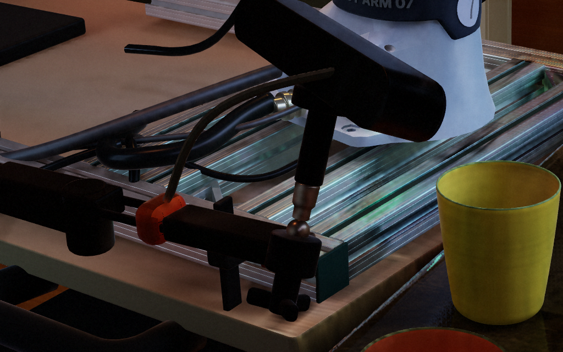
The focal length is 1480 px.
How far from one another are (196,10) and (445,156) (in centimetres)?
60.2

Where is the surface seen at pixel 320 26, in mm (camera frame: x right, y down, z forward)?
(19, -74, 732)

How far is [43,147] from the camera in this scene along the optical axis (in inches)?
51.89

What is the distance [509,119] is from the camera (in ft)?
4.479

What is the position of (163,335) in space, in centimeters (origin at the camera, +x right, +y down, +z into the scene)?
(-9.3, 12.5, 116.0)

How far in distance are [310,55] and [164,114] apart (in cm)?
57.9

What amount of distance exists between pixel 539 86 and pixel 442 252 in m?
0.536

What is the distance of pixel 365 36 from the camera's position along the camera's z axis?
4.150 ft

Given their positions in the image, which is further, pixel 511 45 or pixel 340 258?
pixel 511 45

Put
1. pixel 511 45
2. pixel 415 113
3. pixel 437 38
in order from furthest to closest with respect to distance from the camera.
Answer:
pixel 511 45, pixel 437 38, pixel 415 113

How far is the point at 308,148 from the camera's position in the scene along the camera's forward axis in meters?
0.744

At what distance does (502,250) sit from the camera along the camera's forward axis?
2.888 ft

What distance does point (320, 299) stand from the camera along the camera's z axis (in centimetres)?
113.4

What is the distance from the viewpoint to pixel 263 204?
4.015ft

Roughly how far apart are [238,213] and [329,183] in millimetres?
92

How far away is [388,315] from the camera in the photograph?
935mm
